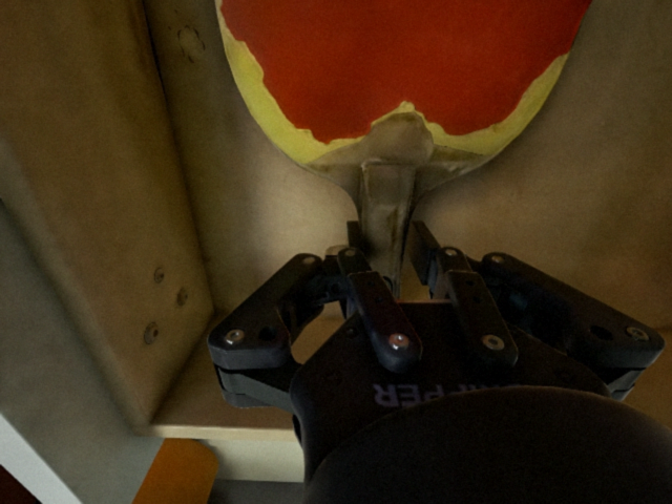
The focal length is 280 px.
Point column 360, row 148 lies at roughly 5 in from the camera.
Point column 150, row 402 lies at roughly 6 in from the camera.
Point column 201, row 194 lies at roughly 7 in from the camera.
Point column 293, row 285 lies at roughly 4 in from the camera.
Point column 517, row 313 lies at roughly 5 in from the camera.
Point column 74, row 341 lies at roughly 5 in from the camera.
